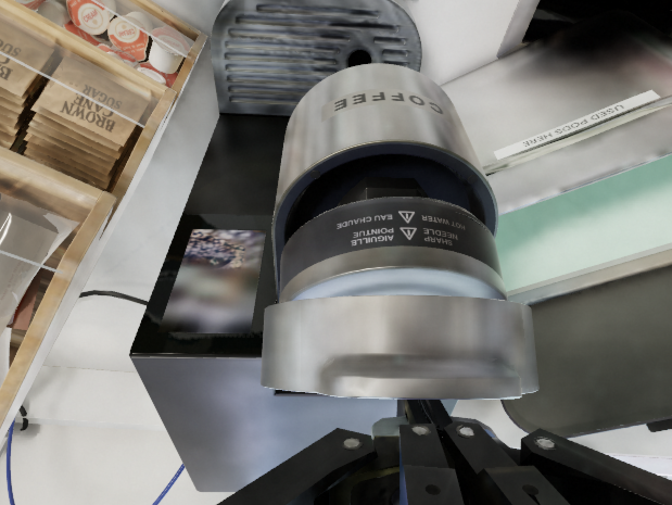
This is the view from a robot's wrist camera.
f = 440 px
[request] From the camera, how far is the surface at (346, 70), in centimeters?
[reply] Depth: 25.8 centimeters.
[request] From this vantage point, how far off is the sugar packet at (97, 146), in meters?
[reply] Depth: 0.321 meters.
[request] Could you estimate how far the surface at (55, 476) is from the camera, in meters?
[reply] 0.734 meters from the camera.
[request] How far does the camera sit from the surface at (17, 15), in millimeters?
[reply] Roughly 296 millimeters.
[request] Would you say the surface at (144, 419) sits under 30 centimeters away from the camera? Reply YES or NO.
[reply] NO.
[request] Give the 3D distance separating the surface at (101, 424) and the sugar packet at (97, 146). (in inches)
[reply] I'd say 25.8 inches.
